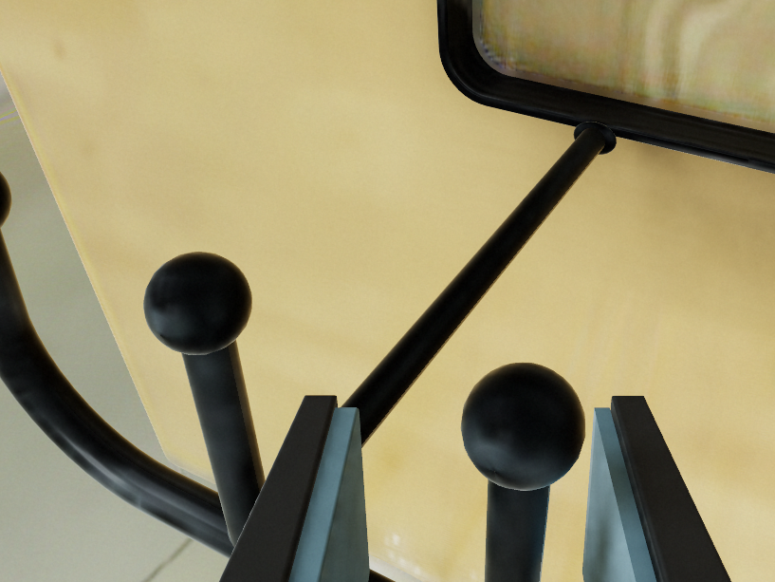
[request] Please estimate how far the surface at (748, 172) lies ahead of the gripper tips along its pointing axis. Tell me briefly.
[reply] 161 mm ahead.
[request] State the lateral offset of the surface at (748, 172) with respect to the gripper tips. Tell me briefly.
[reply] About 90 mm right.
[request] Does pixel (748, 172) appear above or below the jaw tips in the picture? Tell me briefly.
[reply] In the picture, pixel (748, 172) is above the jaw tips.
